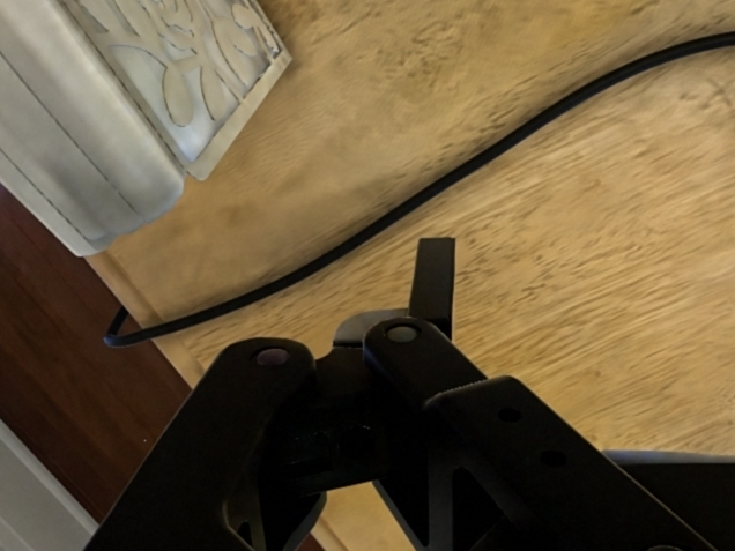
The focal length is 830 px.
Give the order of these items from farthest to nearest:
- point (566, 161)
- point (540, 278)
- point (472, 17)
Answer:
point (540, 278)
point (566, 161)
point (472, 17)

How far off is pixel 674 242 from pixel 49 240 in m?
1.282

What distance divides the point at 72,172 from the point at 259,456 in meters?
0.140

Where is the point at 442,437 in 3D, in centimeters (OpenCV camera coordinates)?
(0.9, 1.9, 10.0)

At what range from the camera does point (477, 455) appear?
9.1cm

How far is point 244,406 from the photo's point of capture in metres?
0.108

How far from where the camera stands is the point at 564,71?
371mm

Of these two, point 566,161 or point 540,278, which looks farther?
point 540,278

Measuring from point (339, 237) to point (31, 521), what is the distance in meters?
1.445

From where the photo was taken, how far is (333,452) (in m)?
0.120

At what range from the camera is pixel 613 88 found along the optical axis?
0.372 metres

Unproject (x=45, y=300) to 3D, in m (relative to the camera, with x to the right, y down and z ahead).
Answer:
(-0.570, 0.044, 1.537)

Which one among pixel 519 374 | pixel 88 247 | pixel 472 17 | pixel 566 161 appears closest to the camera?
pixel 88 247

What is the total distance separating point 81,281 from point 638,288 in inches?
49.88

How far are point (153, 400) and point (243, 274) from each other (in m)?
1.261

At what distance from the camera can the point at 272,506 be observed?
12.3 centimetres

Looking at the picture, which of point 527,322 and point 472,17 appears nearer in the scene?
point 472,17

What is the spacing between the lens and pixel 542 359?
445 millimetres

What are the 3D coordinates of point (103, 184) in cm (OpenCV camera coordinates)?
(-6.8, -2.4, 22.2)

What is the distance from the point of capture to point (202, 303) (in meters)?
0.445

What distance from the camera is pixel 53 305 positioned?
1.540 m

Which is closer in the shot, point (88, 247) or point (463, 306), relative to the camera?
point (88, 247)

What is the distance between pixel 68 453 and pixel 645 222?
1.534 metres
